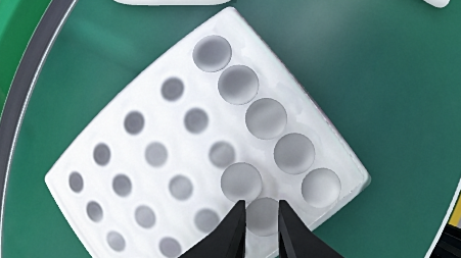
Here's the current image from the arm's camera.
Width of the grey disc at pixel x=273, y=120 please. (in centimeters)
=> approx. 1.9 centimetres
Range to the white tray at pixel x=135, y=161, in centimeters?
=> approx. 11.9 centimetres
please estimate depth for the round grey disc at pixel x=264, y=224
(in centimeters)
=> approx. 11.7 centimetres
